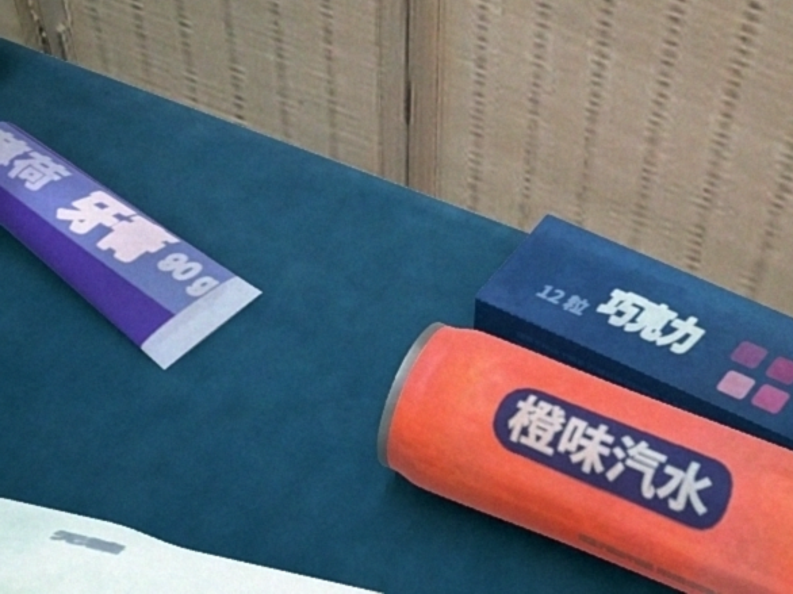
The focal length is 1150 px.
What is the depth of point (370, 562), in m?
0.386
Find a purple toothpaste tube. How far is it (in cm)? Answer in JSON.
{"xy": [43, 187], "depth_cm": 46.6}
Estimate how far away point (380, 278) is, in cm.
47.9
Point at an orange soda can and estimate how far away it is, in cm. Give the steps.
Position in the image: (605, 471)
Edges: (588, 553), (648, 397)
Apparent span = sqrt((648 - 588)**2 + (553 - 397)**2) = 167 px
Real span ~ 5.4 cm
Distance = focal length * real span / apparent span = 1150 * 5.4 / 167 = 37.2 cm
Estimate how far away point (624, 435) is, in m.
0.362
